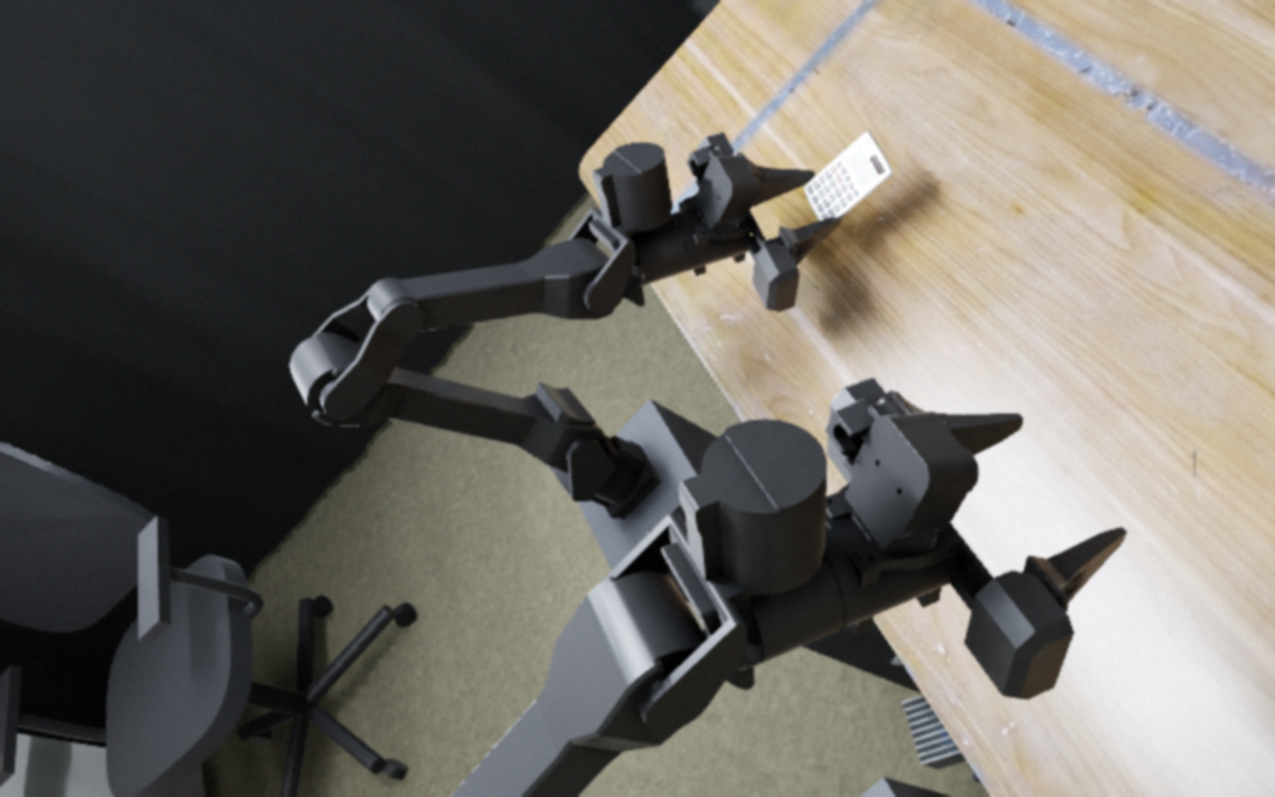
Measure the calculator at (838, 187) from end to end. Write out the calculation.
True size ≈ 8.6 cm
Opposite edges: (813, 209), (881, 151)
Size in the image = sqrt((881 - 813)^2 + (209 - 151)^2) = 89 px
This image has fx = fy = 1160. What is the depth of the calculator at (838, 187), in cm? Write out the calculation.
Distance = focal length * true size / size in the image = 1160 * 8.6 / 89 = 112.1 cm
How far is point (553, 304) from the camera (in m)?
1.06
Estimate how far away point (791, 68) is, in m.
1.34
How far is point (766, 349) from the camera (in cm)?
120.7
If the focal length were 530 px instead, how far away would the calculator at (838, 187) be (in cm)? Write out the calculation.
Distance = focal length * true size / size in the image = 530 * 8.6 / 89 = 51.2 cm
